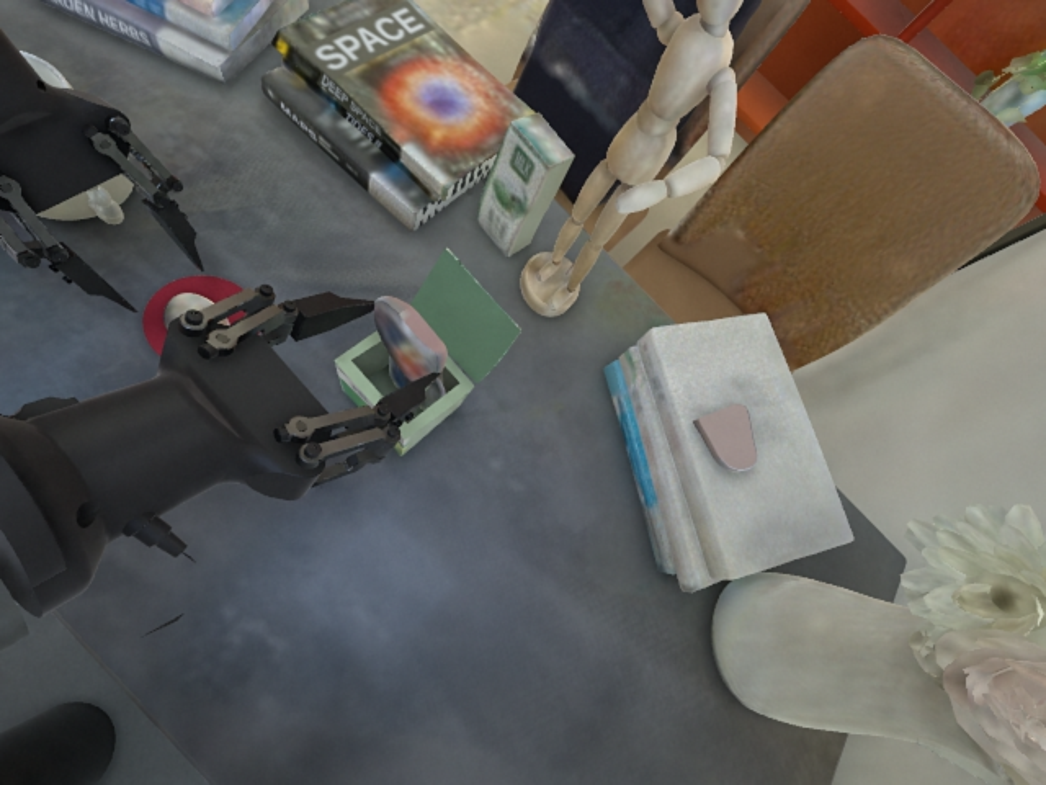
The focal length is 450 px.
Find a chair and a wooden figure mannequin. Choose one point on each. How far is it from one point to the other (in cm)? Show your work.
Chair: pixel (863, 175), depth ≈ 76.4 cm
Wooden figure mannequin: pixel (708, 69), depth ≈ 25.9 cm
Offset in the image plane ≈ 50.6 cm
Depth offset = 76.4 - 25.9 = 50.5 cm
Straight-line distance = √(offset in the image plane² + depth offset²) = √(50.6² + 50.5²) = 71.5 cm
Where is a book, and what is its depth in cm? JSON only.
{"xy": [429, 92], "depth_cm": 48.3}
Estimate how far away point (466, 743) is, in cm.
35.3
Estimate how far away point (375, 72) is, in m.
0.469
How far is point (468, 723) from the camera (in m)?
0.357
